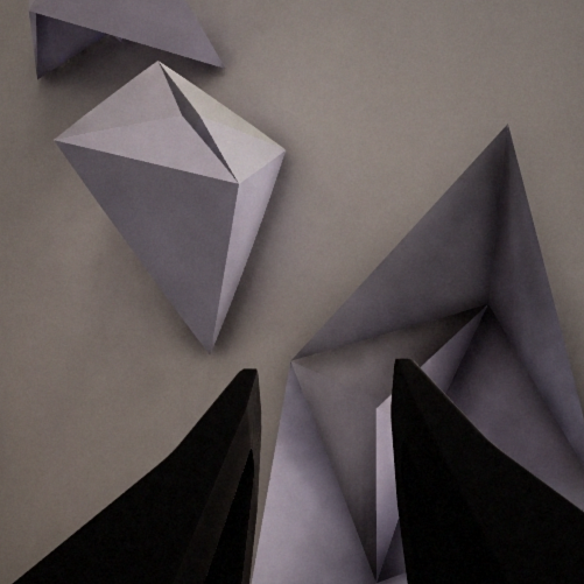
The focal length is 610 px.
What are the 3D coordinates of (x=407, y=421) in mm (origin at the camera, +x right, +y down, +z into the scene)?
(18, 20, 94)

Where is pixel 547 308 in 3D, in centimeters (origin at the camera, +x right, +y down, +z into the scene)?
(7.2, 0.5, 17.2)

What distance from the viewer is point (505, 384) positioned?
20.2cm

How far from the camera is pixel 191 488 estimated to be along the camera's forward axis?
0.07m

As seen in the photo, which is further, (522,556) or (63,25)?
(63,25)

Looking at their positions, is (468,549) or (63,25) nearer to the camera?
(468,549)

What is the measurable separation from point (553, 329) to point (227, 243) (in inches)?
4.79

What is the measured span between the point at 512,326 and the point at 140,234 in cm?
14.6

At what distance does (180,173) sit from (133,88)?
0.07 metres

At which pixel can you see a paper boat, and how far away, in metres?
(187, 216), 0.237 metres

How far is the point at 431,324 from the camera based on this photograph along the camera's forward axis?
0.22m

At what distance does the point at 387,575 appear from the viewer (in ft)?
0.65

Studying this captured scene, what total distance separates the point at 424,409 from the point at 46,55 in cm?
41.8

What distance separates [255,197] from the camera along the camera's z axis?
25.8cm

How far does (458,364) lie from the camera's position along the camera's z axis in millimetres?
215

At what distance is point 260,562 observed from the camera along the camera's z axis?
0.520 feet

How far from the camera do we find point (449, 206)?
0.601 ft

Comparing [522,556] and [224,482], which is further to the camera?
[224,482]
